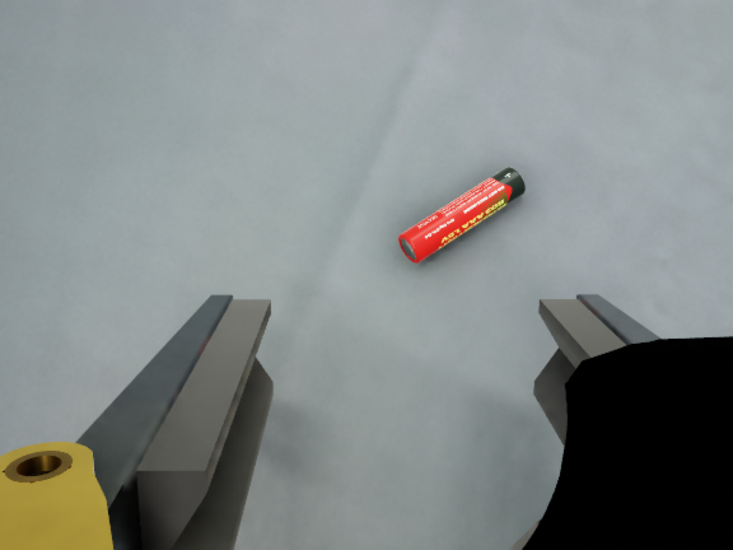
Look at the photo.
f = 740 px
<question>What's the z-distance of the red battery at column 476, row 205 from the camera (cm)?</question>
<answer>23.0 cm</answer>
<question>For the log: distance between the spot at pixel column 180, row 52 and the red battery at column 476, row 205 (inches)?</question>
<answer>4.6 in</answer>
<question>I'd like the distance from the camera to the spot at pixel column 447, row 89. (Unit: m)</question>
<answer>0.258 m</answer>
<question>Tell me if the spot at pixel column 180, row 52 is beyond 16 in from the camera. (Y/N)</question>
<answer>N</answer>
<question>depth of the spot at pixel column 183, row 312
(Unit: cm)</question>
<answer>22.1 cm</answer>
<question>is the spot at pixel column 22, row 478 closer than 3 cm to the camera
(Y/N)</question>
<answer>N</answer>
